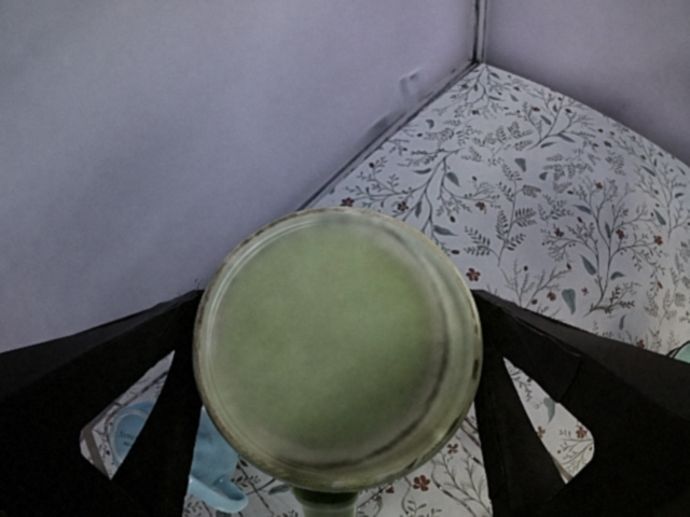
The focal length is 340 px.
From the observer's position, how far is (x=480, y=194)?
1.459 ft

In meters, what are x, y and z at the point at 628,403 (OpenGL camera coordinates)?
(0.035, -0.018, -0.030)

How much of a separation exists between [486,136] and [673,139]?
0.47 metres

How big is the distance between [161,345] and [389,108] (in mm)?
577

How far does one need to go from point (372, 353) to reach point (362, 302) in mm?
10

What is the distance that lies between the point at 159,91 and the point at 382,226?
0.29 meters

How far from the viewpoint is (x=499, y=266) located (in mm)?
384

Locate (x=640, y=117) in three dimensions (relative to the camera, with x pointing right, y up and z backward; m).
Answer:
(0.631, 0.300, -0.499)

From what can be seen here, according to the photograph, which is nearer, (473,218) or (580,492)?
(580,492)

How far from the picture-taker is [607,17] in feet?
1.33

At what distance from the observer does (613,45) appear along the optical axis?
17.26 inches

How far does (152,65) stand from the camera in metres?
0.23

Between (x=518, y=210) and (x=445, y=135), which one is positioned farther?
(x=445, y=135)

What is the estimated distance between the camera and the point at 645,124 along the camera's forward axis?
500 mm

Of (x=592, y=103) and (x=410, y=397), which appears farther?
(x=592, y=103)

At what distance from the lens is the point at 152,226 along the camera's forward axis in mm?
321

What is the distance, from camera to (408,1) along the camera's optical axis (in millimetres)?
430
